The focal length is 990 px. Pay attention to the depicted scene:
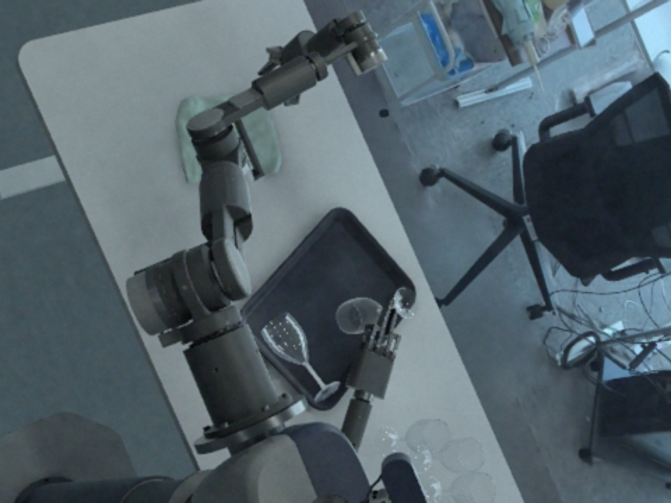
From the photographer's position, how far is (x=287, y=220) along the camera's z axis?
7.309 feet

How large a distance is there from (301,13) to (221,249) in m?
1.114

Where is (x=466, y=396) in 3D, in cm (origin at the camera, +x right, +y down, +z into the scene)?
(31.5, 34.9, 237.7)

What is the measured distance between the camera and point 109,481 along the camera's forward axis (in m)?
2.095

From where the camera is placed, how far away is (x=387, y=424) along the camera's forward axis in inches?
88.45

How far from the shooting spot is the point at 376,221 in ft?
7.722

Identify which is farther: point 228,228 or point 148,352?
point 148,352

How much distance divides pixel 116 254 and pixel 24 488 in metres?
0.871

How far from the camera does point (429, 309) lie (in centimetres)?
237.8

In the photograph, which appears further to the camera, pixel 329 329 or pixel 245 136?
pixel 329 329

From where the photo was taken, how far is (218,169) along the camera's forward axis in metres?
1.620

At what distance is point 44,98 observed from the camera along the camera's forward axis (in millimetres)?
1999

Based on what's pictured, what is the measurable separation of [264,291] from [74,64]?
2.010ft

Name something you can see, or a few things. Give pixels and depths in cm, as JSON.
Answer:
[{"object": "clear wine glass", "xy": [418, 440], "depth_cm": 206.7}]

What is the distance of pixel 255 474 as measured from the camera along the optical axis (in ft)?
4.382

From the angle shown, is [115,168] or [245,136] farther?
[115,168]

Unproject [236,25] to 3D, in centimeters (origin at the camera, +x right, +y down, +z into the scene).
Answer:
(-22.6, -51.7, 227.2)

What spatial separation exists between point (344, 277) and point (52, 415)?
914 millimetres
